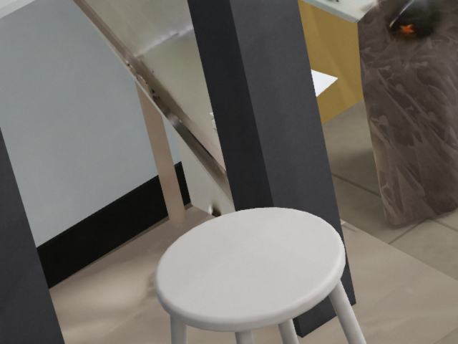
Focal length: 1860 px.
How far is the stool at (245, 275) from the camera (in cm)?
313.3
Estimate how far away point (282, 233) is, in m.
3.105
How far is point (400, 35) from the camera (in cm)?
373.4
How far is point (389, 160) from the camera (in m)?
3.766
